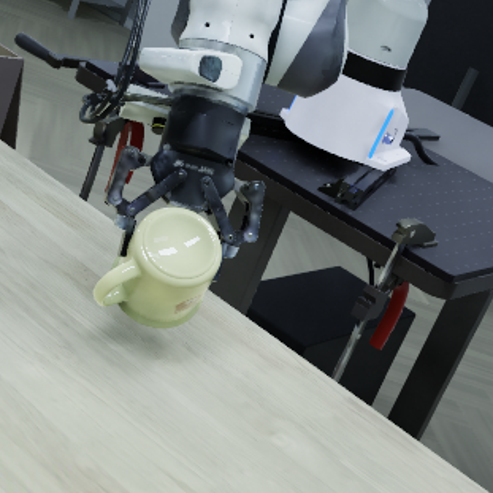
**Question:** Is the yellow mug at column 170, row 244 small enough across to fit a 20 centimetres opening? Write 1 for yes and 0 for no.
**Answer:** 1

**Question:** How far away from the viewer does the yellow mug at column 170, row 244 sit, in cm? Round it. Don't use digits.
**Answer:** one hundred seven centimetres

